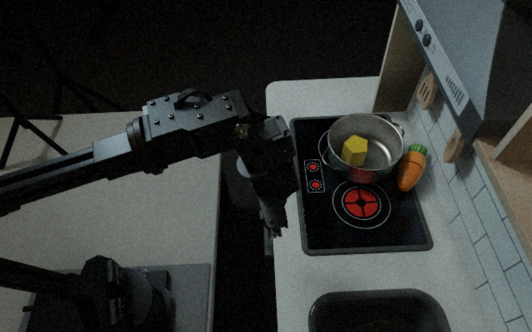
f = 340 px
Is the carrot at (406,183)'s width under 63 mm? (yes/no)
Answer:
Yes
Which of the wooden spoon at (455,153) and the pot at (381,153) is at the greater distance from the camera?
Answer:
pot
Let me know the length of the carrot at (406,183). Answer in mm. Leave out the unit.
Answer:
47
